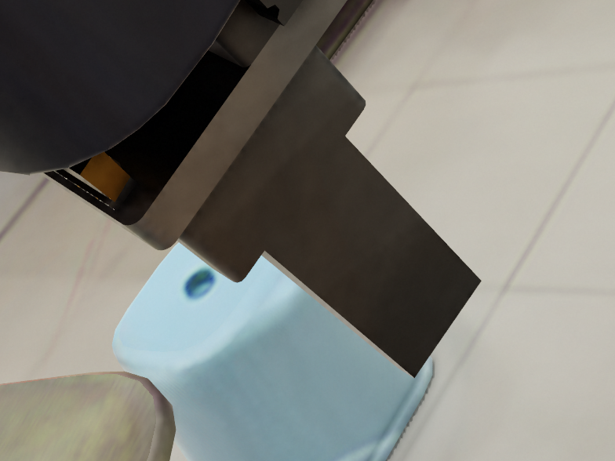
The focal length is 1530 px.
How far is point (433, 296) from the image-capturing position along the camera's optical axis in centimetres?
23.4

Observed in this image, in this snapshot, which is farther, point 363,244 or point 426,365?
point 426,365

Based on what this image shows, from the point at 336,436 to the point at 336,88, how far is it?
143.5cm

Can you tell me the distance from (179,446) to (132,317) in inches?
6.22

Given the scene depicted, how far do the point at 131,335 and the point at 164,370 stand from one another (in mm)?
78

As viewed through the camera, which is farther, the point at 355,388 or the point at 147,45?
the point at 355,388

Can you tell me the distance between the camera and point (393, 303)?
22.8 cm

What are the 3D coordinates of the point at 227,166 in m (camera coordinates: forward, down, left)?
(0.164, -0.007, 0.008)

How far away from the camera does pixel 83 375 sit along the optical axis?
28.5 centimetres

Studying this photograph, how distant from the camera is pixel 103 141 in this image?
5.91 inches

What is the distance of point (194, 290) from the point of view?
1.621m

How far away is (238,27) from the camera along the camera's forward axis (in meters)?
0.157

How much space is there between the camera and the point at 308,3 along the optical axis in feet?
0.533

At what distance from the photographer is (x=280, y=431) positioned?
1579 mm

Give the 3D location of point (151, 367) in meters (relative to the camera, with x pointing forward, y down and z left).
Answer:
(1.579, 0.141, 0.161)

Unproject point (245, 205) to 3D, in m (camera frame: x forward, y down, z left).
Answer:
(0.196, -0.003, 0.008)

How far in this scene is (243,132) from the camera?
0.163 meters

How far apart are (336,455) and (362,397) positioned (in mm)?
71

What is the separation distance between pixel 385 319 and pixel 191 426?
1420mm

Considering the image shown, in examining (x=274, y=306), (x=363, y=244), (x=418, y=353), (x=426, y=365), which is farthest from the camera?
(x=426, y=365)

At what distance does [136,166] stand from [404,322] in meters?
0.080

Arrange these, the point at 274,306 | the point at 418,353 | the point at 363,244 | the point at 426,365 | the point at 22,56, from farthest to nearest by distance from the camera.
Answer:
the point at 426,365 > the point at 274,306 > the point at 418,353 > the point at 363,244 > the point at 22,56
